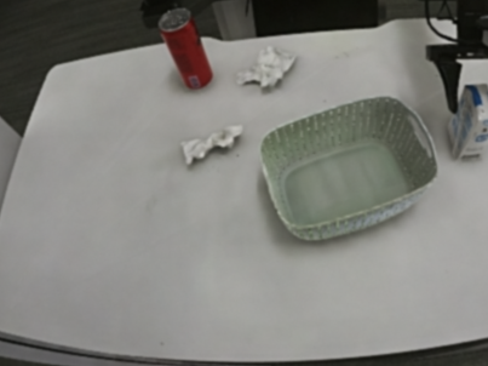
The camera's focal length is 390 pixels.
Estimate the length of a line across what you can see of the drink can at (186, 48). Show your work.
Physical size ≈ 5.6 cm
Edges: (170, 56), (201, 42)
Size in the image = √((201 - 170)² + (56 - 42)²) = 34 px
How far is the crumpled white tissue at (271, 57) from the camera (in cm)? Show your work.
Physical size ≈ 6.0 cm
Edges: (259, 54), (291, 63)
Size in the image = √((291 - 259)² + (63 - 54)²) = 33 px
Depth = focal length × physical size / size in the image = 390 × 6.0 / 33 = 70.9 cm
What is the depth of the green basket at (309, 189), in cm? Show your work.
Physical size ≈ 16.4 cm
Edges: (331, 107), (370, 225)
Size in the image = √((370 - 331)² + (225 - 107)²) = 124 px
Depth = focal length × physical size / size in the image = 390 × 16.4 / 124 = 51.6 cm
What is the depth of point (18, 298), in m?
0.507
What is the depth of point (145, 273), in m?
0.518
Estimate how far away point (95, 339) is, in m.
0.471
